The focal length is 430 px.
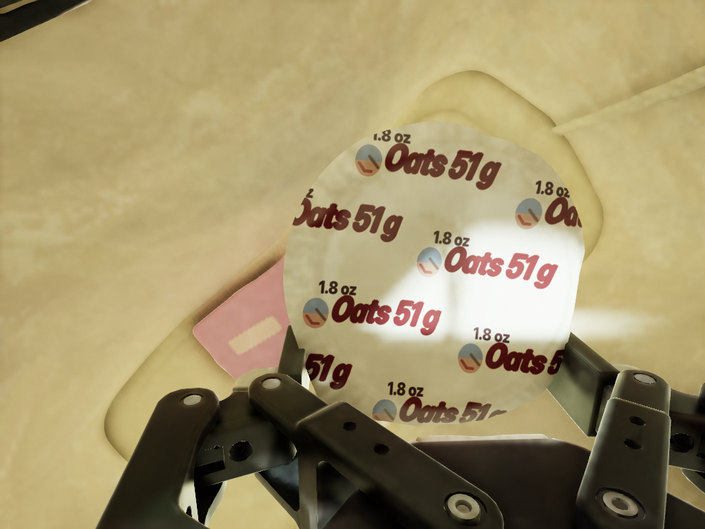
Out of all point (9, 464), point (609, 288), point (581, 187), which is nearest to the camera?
point (9, 464)

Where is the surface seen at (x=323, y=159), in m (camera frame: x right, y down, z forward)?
(-0.012, -0.046, 0.185)

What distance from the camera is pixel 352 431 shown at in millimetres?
85

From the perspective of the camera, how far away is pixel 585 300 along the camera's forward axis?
8.43 inches

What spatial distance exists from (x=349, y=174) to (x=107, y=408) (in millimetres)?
200

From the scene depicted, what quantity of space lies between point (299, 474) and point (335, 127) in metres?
0.126

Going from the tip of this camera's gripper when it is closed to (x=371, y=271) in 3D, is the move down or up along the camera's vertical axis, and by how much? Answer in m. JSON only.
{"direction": "up", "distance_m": 0.025}

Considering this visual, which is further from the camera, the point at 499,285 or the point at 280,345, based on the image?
the point at 280,345

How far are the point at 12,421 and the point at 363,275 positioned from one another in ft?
0.418

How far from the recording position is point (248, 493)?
24.8 centimetres

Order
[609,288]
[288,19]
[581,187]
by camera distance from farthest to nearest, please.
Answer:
1. [581,187]
2. [609,288]
3. [288,19]

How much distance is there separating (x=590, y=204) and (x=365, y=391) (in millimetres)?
172

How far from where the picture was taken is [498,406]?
0.139 metres

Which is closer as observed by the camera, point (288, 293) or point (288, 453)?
point (288, 453)

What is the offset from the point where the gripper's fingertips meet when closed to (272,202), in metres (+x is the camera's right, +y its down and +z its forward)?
(-0.060, -0.054, 0.016)

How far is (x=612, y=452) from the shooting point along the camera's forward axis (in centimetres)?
8.0

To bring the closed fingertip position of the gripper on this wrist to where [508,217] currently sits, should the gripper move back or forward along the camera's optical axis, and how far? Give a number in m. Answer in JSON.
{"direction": "back", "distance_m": 0.035}

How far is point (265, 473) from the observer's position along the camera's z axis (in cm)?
11.0

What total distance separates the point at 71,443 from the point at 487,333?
195 millimetres

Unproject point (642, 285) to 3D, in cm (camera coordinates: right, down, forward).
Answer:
(12.9, 0.9, 19.0)

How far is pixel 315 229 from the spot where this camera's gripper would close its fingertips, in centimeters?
6.6

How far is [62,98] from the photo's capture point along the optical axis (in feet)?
0.280

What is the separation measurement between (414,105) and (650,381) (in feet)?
0.551

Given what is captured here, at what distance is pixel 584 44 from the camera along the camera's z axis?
157 millimetres

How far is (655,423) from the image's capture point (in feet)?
0.289

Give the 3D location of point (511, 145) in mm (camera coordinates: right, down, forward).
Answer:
(49, -36, 130)

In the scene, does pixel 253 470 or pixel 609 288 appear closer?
pixel 253 470
